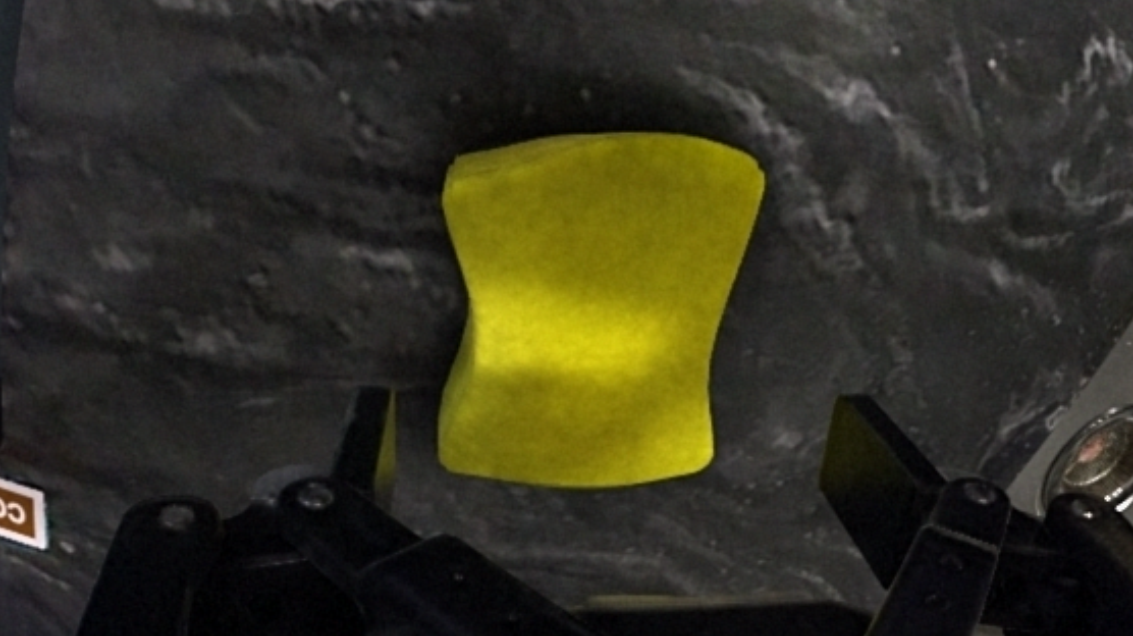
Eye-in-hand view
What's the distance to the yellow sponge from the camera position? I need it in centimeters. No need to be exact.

20 centimetres

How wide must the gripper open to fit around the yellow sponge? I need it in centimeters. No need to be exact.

6 centimetres

